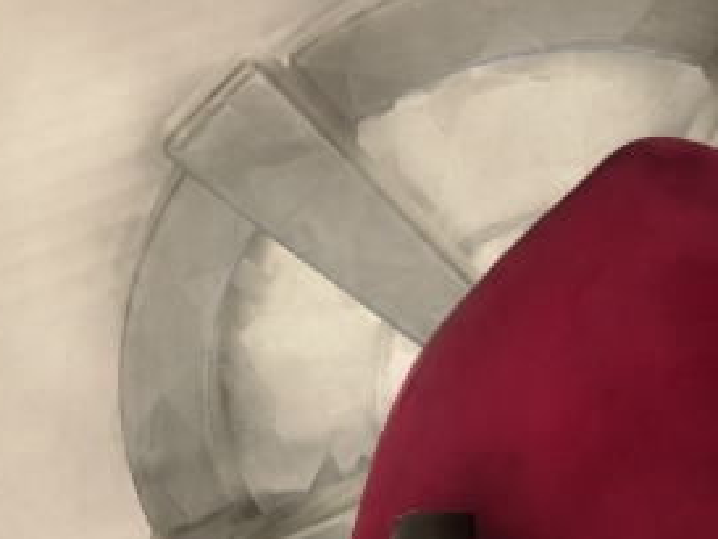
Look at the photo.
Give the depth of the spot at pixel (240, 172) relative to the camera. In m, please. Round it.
0.24m
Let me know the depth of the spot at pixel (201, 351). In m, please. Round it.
0.26m
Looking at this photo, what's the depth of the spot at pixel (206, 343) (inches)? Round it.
10in
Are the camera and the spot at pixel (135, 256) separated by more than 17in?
No
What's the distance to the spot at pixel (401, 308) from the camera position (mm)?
247mm
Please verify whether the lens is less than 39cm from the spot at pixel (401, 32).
Yes
